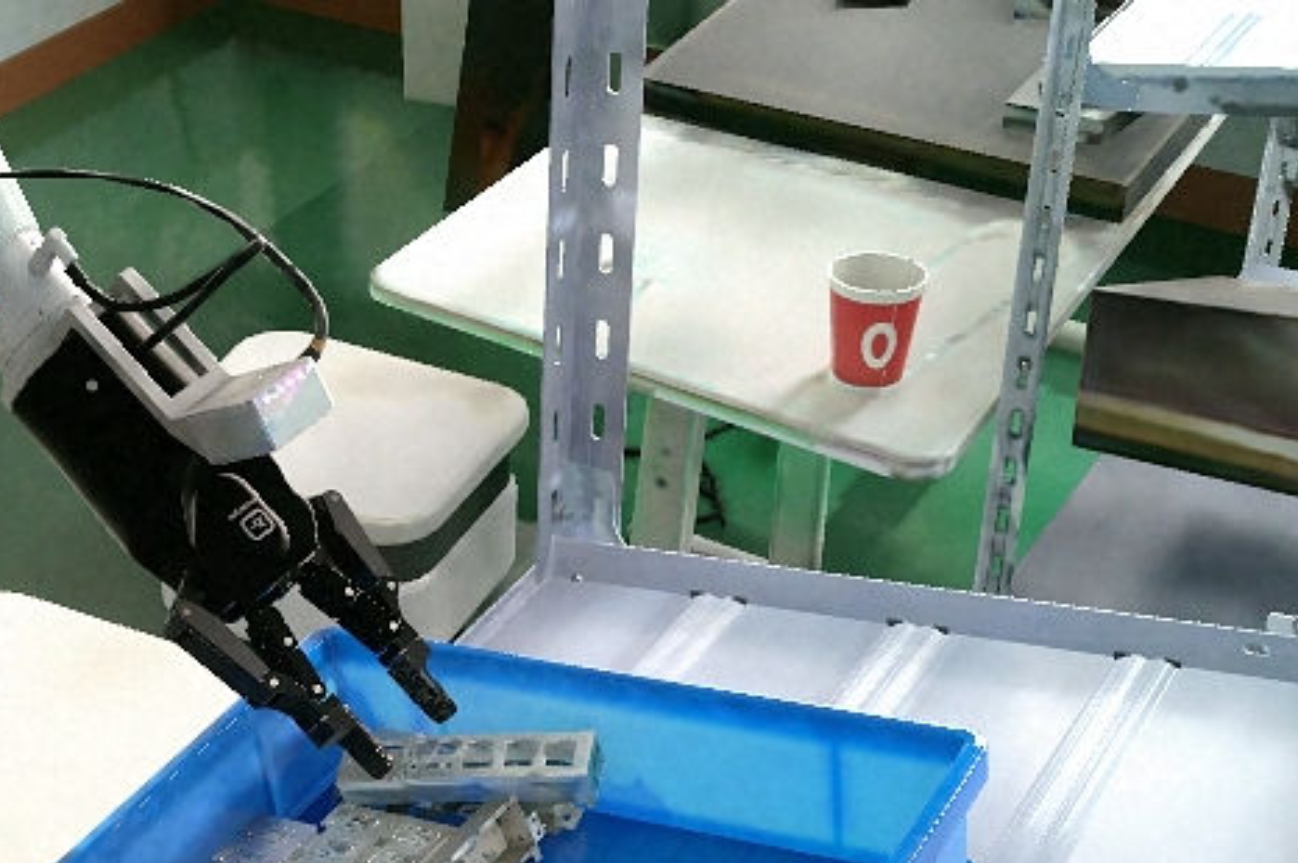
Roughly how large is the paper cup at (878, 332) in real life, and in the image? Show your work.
Real span ≈ 13.0 cm
Opposite edges: (878, 254), (878, 386)
Span in the image = 386 - 254 = 132 px
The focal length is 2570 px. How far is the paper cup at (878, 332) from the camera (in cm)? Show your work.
Distance from the camera = focal length · real span / span in the image = 2570 · 13.0 / 132 = 253.1 cm
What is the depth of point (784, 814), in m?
1.195
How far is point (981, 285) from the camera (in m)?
2.641
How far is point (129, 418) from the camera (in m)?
1.177
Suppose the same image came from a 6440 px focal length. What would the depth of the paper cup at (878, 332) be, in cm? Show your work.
Distance from the camera = focal length · real span / span in the image = 6440 · 13.0 / 132 = 634.2 cm
